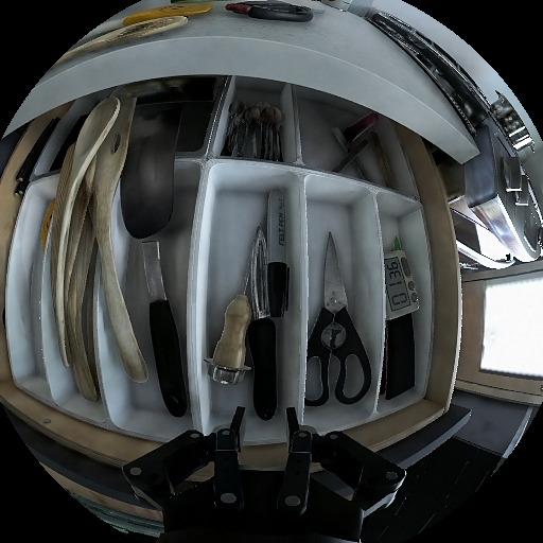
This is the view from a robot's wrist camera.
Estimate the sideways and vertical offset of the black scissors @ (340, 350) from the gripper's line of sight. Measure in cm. 7.9 centimeters right / 4.3 centimeters up
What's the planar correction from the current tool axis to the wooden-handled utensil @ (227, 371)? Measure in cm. 3.4 centimeters left / 3.5 centimeters up
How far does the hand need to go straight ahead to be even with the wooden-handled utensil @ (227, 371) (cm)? roughly 1.8 centimeters
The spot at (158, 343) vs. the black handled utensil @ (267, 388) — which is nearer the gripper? the black handled utensil @ (267, 388)
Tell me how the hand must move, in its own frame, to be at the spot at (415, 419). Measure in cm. 17.1 centimeters right / 4.9 centimeters down / 2.0 centimeters forward
